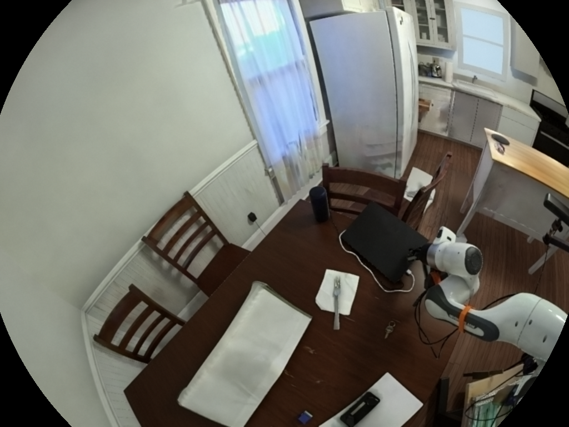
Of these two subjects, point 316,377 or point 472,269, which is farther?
point 316,377

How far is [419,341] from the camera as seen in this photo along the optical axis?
0.526m

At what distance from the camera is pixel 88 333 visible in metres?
0.690

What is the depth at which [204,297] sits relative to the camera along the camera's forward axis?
162.2 centimetres

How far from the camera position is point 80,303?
778mm

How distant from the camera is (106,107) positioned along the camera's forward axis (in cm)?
67.2

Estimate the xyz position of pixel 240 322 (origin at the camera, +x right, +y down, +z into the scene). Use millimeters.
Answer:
(-138, 342, 579)

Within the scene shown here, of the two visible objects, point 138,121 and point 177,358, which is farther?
point 138,121

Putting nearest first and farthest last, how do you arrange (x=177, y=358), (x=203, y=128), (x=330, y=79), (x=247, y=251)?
(x=177, y=358) < (x=203, y=128) < (x=247, y=251) < (x=330, y=79)

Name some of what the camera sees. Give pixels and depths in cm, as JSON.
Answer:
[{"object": "black laptop", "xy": [372, 237], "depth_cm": 82.4}, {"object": "white napkin", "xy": [347, 293], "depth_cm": 74.2}, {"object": "chair", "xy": [223, 269], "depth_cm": 135.6}]

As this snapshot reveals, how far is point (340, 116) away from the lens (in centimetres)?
190.6

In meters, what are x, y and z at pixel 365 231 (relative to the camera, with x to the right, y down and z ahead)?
(0.354, 0.078, 0.853)

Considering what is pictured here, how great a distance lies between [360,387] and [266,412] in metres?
0.339

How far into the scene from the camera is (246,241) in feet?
6.001

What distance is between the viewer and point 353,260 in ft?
2.728

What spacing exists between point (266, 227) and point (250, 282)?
1.080 meters

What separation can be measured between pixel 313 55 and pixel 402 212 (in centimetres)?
164.2

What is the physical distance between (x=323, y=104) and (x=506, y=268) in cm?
246.3
